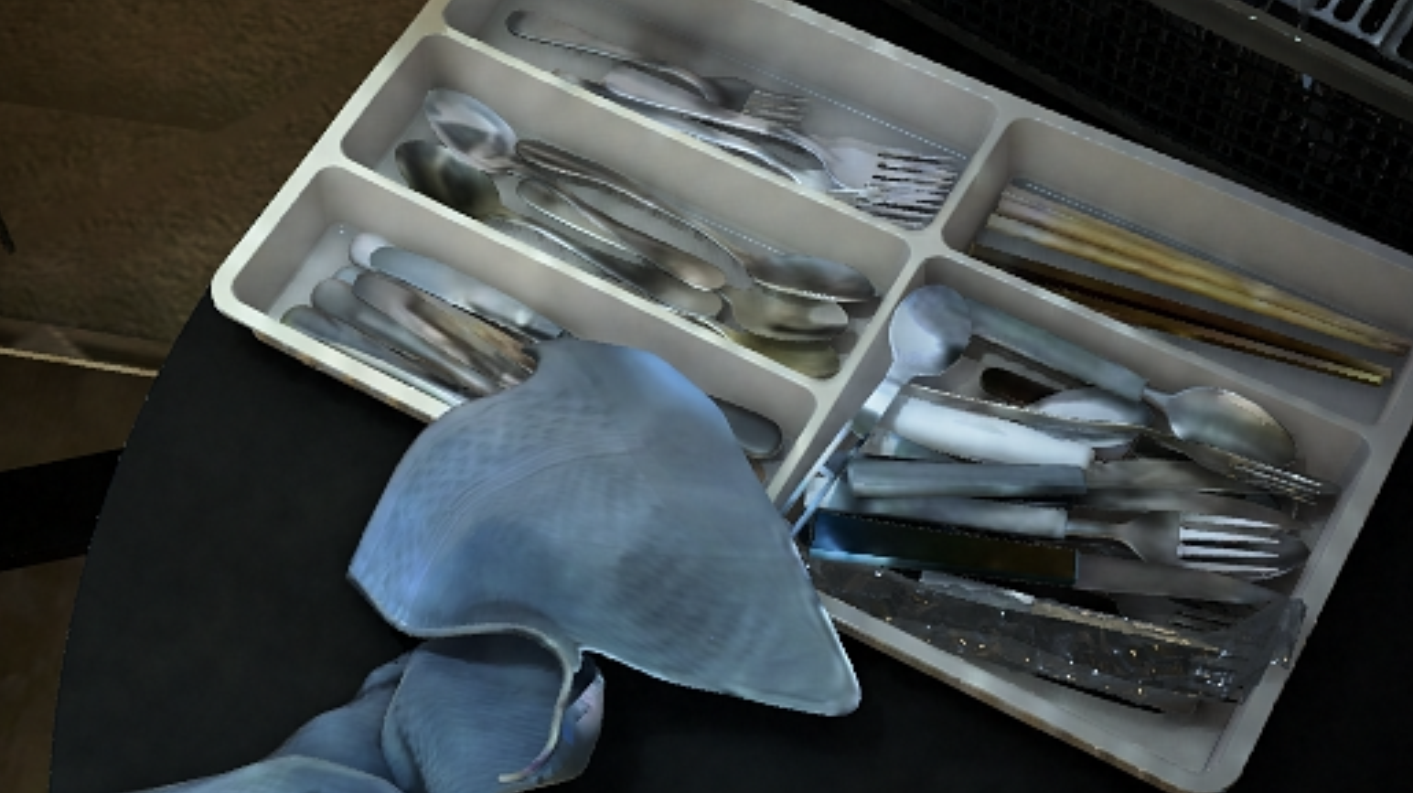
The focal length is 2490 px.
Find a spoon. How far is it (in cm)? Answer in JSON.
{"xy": [1200, 423], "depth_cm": 110.3}
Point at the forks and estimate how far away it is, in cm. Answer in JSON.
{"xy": [728, 94], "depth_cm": 124.7}
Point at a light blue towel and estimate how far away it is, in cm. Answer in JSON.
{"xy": [514, 528], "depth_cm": 104.3}
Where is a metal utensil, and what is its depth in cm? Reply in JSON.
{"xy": [626, 83], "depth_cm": 125.1}
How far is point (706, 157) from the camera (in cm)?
118.3
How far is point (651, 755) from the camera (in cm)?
106.7
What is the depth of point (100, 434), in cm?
203.3
